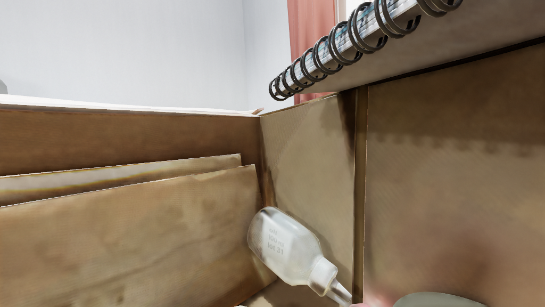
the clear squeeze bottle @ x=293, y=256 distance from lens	198 mm
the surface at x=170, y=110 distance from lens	226 mm
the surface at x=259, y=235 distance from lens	223 mm
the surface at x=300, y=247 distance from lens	201 mm
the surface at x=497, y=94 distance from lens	125 mm
